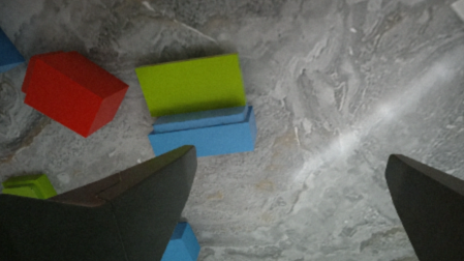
<question>Teleop here, how wide is the green toy brick at (211, 86) so I can set the jaws?</question>
<answer>32mm</answer>
<question>Longest side of the green toy brick at (211, 86) — how long?</question>
<answer>65mm</answer>
<question>Work out how far the blue toy brick at (207, 139) is from the camera's viewpoint.</question>
<answer>166mm</answer>
